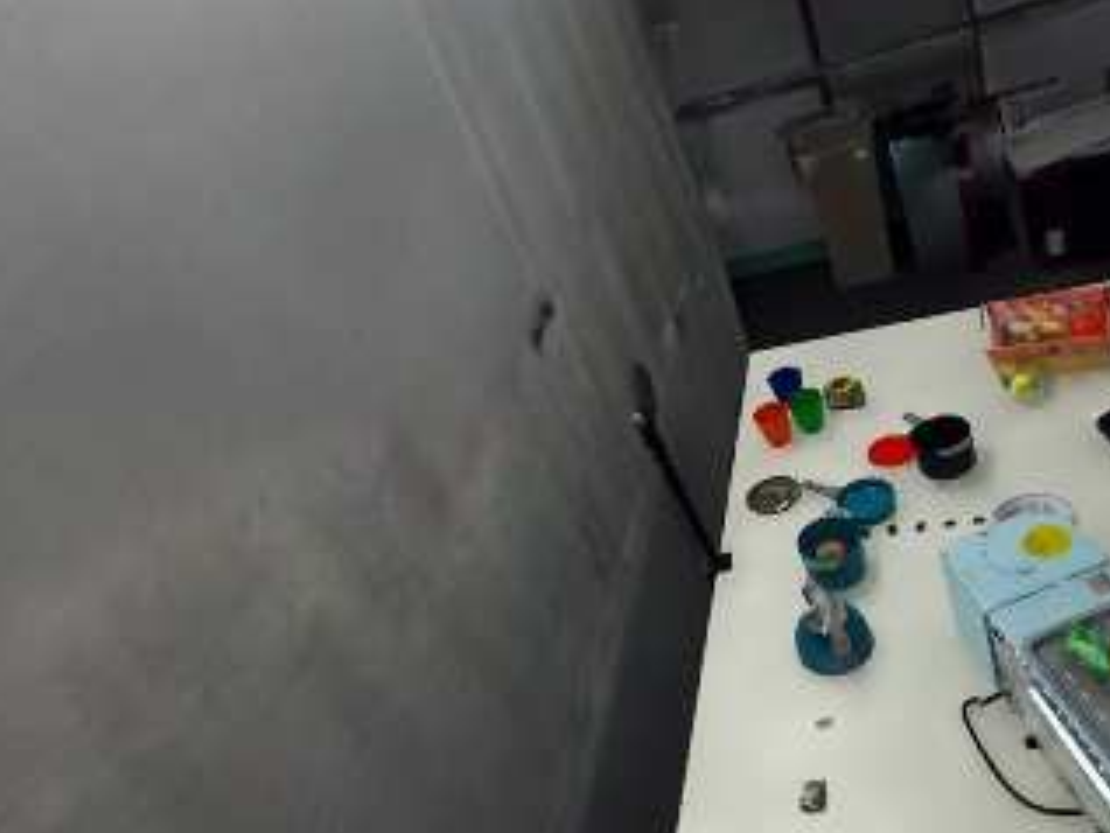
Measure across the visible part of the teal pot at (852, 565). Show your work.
True size ≈ 13.6 cm
Edge pixels: (819, 516), (847, 587)
Size in the image = sqrt((847 - 819)^2 + (587 - 516)^2) = 76 px
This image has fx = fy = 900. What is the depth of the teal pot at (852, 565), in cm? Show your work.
Depth = focal length * true size / size in the image = 900 * 13.6 / 76 = 161.1 cm
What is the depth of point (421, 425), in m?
1.363
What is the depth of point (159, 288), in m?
0.946
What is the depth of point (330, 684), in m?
1.087
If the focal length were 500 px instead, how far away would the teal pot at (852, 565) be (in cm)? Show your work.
Depth = focal length * true size / size in the image = 500 * 13.6 / 76 = 89.5 cm
